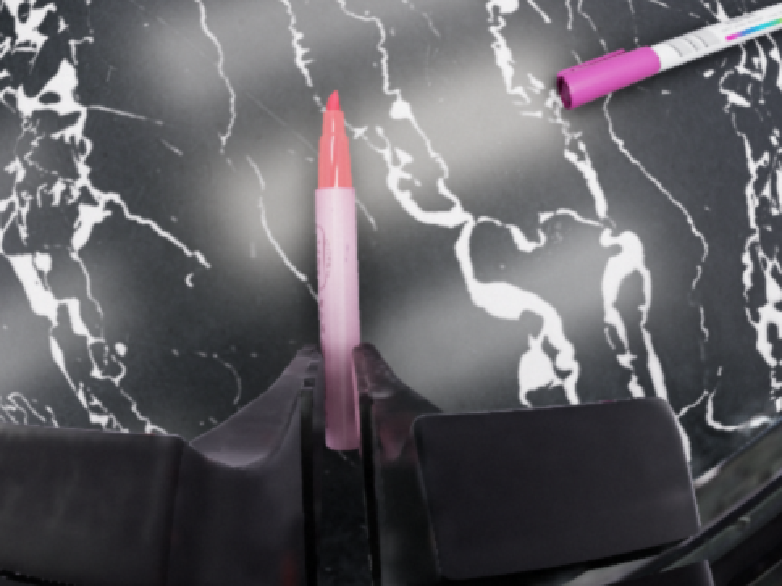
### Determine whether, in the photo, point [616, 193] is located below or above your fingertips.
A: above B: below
A: above

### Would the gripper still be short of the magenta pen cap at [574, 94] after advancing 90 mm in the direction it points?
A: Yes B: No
B: No

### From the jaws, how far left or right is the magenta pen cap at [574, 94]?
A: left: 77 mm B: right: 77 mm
B: right: 77 mm

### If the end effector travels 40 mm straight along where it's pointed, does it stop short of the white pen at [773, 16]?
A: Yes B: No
A: Yes

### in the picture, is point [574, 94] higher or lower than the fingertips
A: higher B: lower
A: higher

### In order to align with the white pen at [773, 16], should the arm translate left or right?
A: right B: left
A: right

